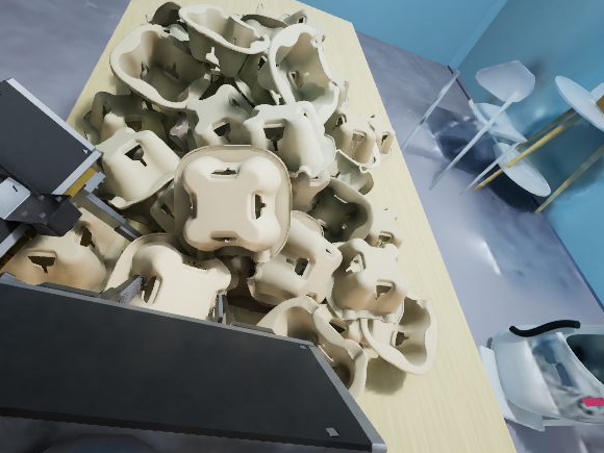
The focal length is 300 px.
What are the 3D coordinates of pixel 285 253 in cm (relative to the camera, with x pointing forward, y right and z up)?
(30.3, -1.6, -2.8)

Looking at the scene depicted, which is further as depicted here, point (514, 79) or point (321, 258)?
point (514, 79)

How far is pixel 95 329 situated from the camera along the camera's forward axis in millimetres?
109

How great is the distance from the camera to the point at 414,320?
397 mm

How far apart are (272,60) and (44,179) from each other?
0.753ft

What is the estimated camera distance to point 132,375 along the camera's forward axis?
90 millimetres

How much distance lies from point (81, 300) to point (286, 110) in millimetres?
231

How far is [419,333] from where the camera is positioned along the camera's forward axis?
370 mm

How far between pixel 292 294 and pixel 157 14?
0.48 m

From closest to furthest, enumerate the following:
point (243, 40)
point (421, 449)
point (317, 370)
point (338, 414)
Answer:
point (338, 414)
point (317, 370)
point (421, 449)
point (243, 40)

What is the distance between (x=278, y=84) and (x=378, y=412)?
38.0 centimetres

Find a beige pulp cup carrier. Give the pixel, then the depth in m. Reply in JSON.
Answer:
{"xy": [218, 205], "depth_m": 0.231}

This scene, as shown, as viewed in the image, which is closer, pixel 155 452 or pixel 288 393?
pixel 155 452

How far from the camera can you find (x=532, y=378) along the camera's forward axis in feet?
3.74

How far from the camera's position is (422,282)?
18.59 inches

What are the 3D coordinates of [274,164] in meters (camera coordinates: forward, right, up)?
(0.274, -0.025, 0.057)

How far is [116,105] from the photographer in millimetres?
387

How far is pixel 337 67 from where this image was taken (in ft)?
2.58
